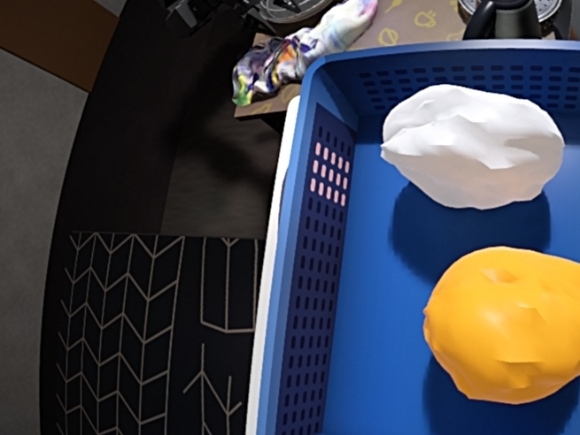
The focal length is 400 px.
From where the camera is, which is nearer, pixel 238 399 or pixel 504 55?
pixel 504 55

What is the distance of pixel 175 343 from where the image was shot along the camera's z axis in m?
1.85

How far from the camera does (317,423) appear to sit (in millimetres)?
341

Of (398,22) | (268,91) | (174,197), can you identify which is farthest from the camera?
(174,197)

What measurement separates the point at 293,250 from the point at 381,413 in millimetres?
169

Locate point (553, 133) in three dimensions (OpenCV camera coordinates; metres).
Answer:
(0.169, -0.060, 0.216)

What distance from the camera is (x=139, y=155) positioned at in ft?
7.93

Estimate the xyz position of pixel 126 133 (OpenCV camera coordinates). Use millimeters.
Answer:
(-1132, -587, 2566)

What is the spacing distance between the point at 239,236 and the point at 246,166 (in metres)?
0.34

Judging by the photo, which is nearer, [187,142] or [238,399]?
[238,399]

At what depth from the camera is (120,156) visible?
8.306 feet

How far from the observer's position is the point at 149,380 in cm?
190.1

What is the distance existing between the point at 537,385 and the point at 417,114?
202 mm

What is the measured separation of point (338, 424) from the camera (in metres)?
0.34

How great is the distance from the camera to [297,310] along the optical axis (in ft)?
1.07

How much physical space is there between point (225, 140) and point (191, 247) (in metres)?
0.58

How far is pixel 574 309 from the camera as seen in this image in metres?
0.17
